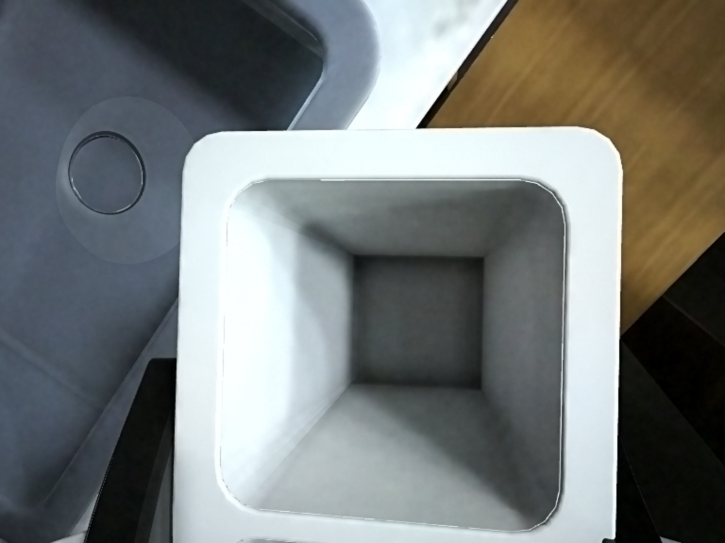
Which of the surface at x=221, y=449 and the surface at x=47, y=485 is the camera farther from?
the surface at x=47, y=485
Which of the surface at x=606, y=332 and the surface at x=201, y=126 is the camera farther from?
the surface at x=201, y=126
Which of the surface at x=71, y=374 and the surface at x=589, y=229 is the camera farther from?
the surface at x=71, y=374
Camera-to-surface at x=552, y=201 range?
68 millimeters
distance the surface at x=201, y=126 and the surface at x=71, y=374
147 millimeters
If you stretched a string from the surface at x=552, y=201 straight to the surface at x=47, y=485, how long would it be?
268 millimeters
